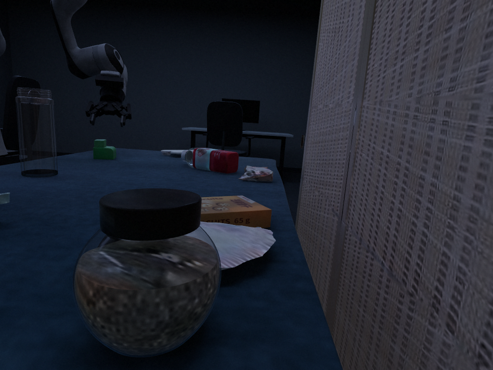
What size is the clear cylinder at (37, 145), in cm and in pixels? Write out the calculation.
Physical size ≈ 18.8 cm
Opposite edges: (33, 88), (40, 177)
Size in the image = sqrt((40 - 33)^2 + (177 - 88)^2) = 89 px
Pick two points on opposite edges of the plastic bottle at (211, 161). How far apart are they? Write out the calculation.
Physical size ≈ 6.7 cm
Opposite edges: (210, 170), (213, 148)
Size in the image = sqrt((213 - 210)^2 + (170 - 148)^2) = 22 px
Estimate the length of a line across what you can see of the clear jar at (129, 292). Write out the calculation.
Physical size ≈ 8.6 cm
Opposite edges: (73, 294), (219, 290)
Size in the image = sqrt((219 - 73)^2 + (294 - 290)^2) = 146 px
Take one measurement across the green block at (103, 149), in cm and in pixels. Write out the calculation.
Physical size ≈ 7.2 cm
Opposite edges: (93, 149), (115, 149)
Size in the image = 115 - 93 = 22 px
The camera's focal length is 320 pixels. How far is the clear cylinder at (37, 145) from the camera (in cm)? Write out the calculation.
Depth = focal length * physical size / size in the image = 320 * 18.8 / 89 = 67.6 cm
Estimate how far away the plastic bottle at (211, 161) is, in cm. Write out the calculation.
Depth = focal length * physical size / size in the image = 320 * 6.7 / 22 = 97.5 cm
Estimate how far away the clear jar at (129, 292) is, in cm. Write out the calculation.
Depth = focal length * physical size / size in the image = 320 * 8.6 / 146 = 18.8 cm
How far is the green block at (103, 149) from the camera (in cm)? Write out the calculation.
Depth = focal length * physical size / size in the image = 320 * 7.2 / 22 = 104.7 cm
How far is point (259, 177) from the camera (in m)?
0.81
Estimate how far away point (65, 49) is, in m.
1.11
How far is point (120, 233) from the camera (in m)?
0.18
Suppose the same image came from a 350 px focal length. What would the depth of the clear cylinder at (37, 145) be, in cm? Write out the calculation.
Depth = focal length * physical size / size in the image = 350 * 18.8 / 89 = 73.9 cm
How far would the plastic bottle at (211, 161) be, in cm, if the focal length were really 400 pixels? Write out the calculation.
Depth = focal length * physical size / size in the image = 400 * 6.7 / 22 = 121.8 cm
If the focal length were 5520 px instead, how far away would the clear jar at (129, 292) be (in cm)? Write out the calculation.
Depth = focal length * physical size / size in the image = 5520 * 8.6 / 146 = 325.2 cm
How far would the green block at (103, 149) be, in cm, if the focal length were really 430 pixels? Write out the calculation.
Depth = focal length * physical size / size in the image = 430 * 7.2 / 22 = 140.7 cm
